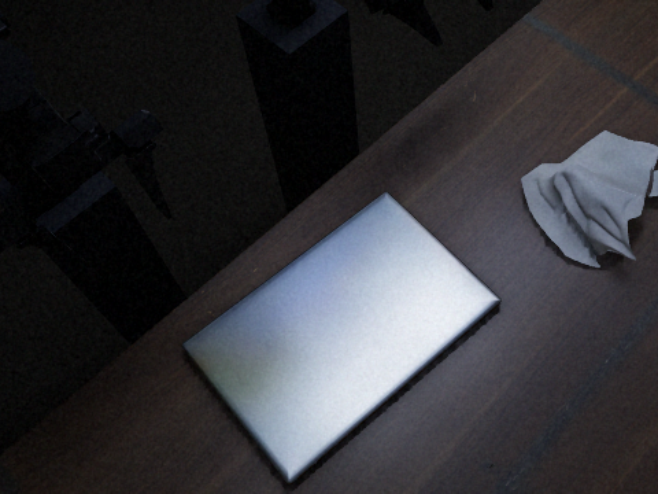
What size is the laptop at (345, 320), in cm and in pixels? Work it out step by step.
Real size ≈ 35.9 cm
Opposite edges: (235, 415), (439, 240)
Apparent size = √((439 − 235)² + (415 − 240)²) = 269 px
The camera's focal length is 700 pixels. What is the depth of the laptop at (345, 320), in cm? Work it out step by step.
Distance from the camera = focal length × real size ÷ apparent size = 700 × 35.9 ÷ 269 = 93.4 cm
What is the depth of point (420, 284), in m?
0.946
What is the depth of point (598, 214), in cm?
94.2
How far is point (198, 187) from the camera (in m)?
2.105
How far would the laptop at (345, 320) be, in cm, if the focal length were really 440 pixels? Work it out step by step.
Distance from the camera = focal length × real size ÷ apparent size = 440 × 35.9 ÷ 269 = 58.7 cm
